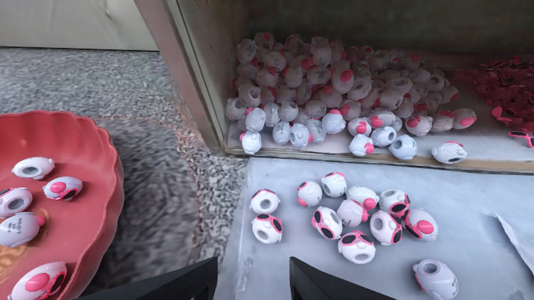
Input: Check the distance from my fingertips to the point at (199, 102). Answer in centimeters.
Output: 12.4
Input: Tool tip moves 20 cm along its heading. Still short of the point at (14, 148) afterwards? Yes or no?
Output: No.
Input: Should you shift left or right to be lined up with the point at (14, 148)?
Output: left
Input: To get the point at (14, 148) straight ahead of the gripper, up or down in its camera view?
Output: up
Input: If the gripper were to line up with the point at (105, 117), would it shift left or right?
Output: left
